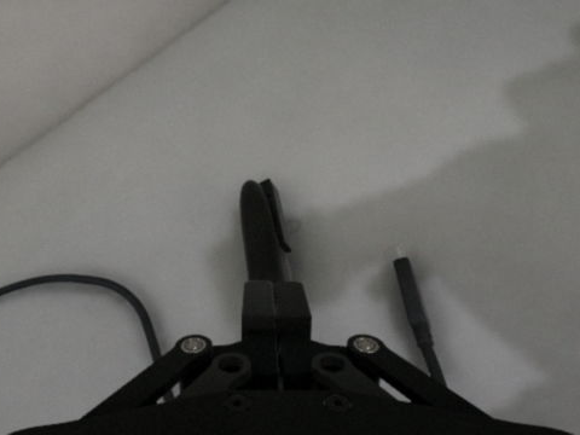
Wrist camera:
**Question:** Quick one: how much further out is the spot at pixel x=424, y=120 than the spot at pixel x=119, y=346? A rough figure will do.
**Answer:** About 0.05 m.

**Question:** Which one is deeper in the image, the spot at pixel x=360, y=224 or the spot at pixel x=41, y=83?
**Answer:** The spot at pixel x=41, y=83.

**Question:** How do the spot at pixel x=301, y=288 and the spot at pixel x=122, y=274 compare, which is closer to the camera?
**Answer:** The spot at pixel x=301, y=288.

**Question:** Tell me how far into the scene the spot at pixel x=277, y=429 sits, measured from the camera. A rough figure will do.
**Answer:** About 0.07 m.

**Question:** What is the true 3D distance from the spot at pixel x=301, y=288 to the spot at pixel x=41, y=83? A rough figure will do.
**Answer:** About 0.33 m.

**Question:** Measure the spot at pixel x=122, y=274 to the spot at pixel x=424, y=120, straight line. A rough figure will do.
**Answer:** About 0.19 m.

